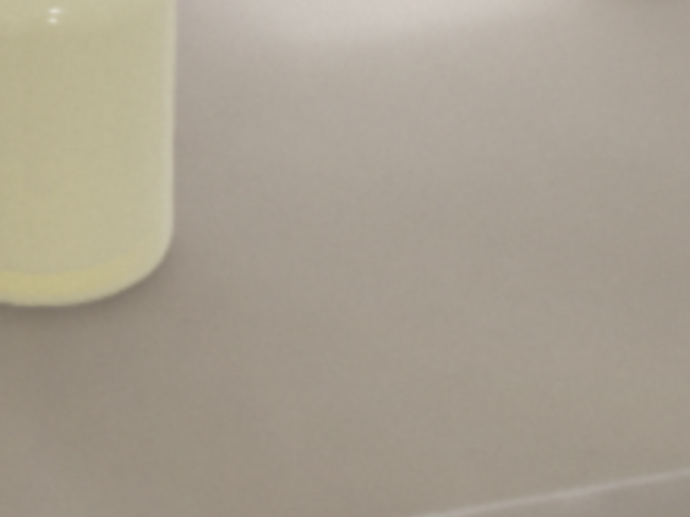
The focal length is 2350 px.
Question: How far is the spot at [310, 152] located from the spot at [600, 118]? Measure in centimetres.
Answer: 5.3 centimeters

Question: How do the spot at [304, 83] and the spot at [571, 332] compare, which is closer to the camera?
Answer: the spot at [571, 332]

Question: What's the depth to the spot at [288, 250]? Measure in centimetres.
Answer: 37.0 centimeters

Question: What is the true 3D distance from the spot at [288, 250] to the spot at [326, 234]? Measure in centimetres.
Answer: 0.8 centimeters

